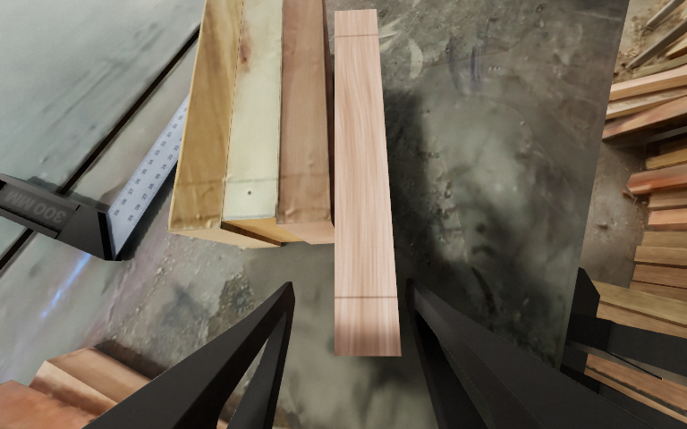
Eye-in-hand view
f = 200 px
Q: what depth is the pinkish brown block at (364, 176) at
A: 92 mm
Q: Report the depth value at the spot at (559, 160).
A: 176 mm
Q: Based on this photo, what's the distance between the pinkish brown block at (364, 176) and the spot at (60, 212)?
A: 257 mm
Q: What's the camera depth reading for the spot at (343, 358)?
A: 145 mm
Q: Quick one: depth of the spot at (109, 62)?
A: 224 mm
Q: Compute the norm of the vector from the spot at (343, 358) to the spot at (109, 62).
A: 382 mm
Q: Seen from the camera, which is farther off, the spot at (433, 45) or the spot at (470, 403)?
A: the spot at (433, 45)
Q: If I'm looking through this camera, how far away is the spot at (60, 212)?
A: 169 mm
